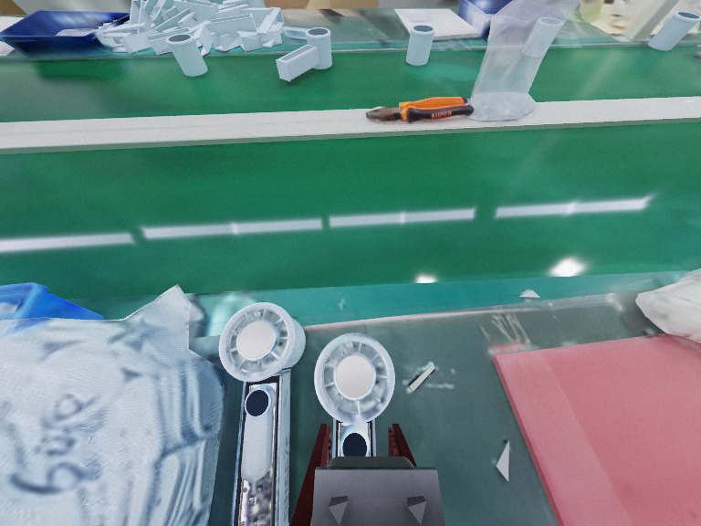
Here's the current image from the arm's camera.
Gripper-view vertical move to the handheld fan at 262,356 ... Up.
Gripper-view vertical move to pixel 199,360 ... Up.
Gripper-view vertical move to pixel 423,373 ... Up.
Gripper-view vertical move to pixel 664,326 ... Up.
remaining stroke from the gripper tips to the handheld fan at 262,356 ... 0.7 inches.
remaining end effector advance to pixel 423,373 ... 2.7 inches.
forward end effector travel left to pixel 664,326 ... 2.5 inches.
